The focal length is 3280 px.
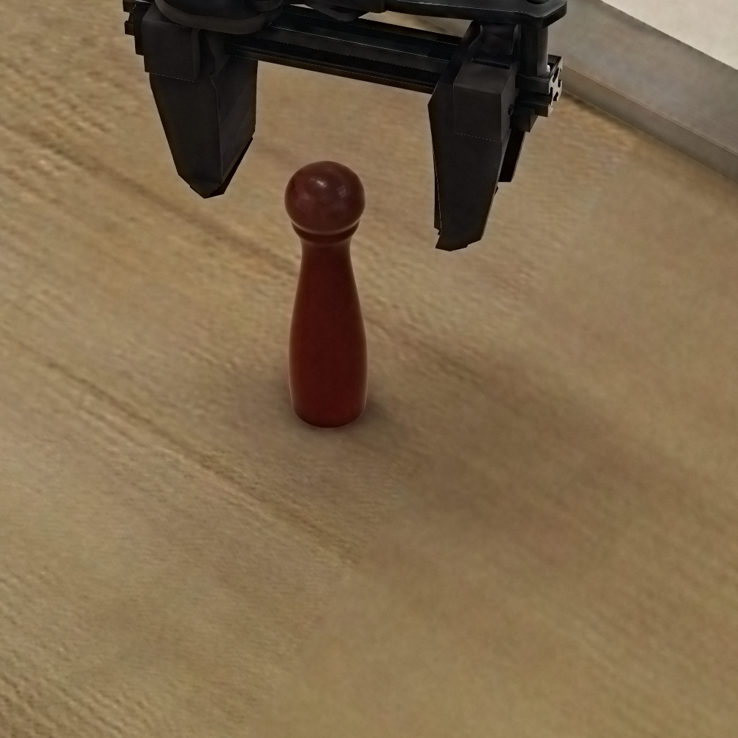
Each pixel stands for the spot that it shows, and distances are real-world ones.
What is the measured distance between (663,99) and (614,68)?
0.02 meters

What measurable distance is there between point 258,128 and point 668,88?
0.368ft

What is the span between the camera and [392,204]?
2.788 feet

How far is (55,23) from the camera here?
2.990 feet

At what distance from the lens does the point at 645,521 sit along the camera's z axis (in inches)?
29.96

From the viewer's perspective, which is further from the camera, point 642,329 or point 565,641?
point 642,329

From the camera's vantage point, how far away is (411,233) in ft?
2.76

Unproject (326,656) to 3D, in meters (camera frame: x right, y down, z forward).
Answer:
(-0.009, 0.064, 0.729)

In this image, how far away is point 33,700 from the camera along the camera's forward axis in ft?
2.36

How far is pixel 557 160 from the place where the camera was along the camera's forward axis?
0.86 m

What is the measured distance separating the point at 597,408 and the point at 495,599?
70 millimetres

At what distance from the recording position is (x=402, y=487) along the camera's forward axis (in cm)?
77.0

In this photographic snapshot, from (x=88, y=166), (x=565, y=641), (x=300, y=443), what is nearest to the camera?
(x=565, y=641)

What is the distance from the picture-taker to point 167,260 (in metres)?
0.83

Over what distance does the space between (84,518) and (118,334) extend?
66mm

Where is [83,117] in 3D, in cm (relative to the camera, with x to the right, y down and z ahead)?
(-7.7, -6.8, 87.9)

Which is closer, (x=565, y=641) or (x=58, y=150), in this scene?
(x=565, y=641)

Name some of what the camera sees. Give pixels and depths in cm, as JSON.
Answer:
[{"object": "dark red pin", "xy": [319, 336], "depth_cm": 76.6}]
